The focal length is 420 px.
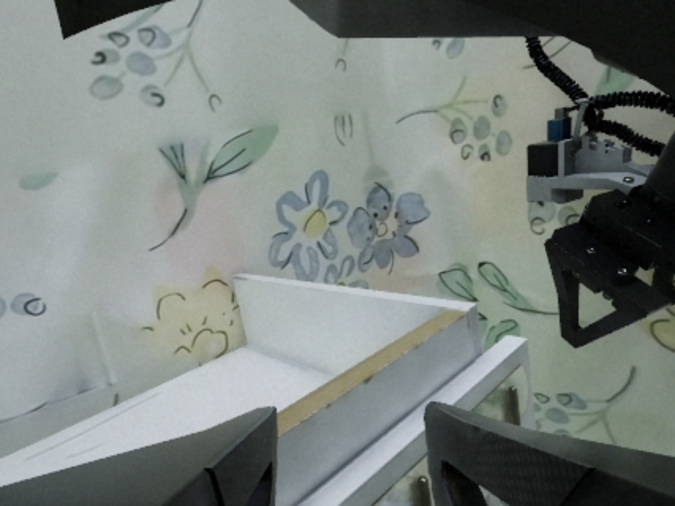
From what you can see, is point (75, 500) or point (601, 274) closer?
point (75, 500)

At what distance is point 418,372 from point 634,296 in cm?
13.9

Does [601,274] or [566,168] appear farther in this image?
[566,168]

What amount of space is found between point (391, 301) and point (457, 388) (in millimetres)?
68

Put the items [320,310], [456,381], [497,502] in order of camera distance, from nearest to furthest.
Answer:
1. [456,381]
2. [497,502]
3. [320,310]

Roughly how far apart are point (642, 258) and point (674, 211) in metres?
0.032

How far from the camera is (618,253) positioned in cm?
25.7

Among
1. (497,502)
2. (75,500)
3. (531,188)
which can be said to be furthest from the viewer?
(531,188)

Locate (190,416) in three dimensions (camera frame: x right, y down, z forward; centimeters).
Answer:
(-10.4, 11.6, 29.1)

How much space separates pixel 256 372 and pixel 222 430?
28.8 cm

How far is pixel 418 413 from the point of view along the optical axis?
184mm

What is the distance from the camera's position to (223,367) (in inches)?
14.29

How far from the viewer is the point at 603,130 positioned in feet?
1.011

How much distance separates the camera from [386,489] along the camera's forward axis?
157mm

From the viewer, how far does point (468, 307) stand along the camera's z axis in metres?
0.219

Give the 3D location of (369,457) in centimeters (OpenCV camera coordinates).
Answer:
(1.2, 7.8, 16.1)

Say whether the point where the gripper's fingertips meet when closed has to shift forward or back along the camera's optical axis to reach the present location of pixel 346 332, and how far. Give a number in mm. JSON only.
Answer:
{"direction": "forward", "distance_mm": 186}

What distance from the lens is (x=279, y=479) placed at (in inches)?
5.35

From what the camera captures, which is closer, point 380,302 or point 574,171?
point 380,302

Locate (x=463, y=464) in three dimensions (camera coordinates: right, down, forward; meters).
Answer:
(0.023, 0.039, 0.079)

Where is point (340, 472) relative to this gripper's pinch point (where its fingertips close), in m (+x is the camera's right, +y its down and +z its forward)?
(-0.002, 0.038, 0.051)

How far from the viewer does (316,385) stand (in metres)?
0.308

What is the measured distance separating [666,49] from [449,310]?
0.213 metres

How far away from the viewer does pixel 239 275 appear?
389 millimetres

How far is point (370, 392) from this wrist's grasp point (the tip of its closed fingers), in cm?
6.3

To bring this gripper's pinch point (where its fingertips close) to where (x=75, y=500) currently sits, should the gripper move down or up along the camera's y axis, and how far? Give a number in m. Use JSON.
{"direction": "up", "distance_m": 0.023}

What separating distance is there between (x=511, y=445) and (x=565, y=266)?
0.239m
